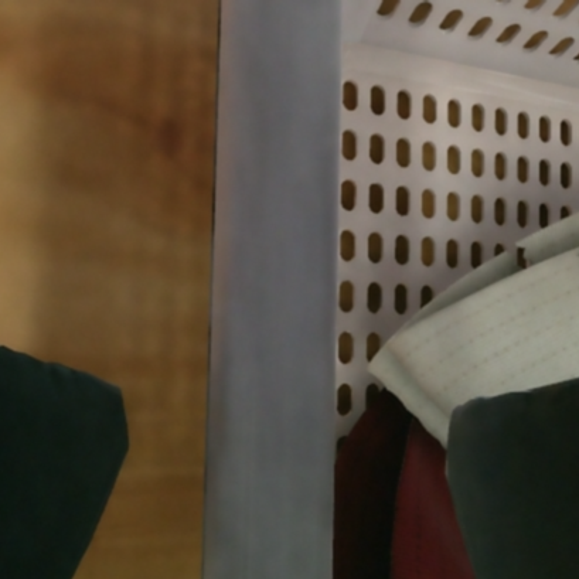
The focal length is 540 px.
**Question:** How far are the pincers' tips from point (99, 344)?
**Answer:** Distance is 9.2 centimetres.

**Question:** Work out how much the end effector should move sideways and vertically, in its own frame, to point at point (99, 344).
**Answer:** Go 5.5 centimetres to the left and 3.4 centimetres down.

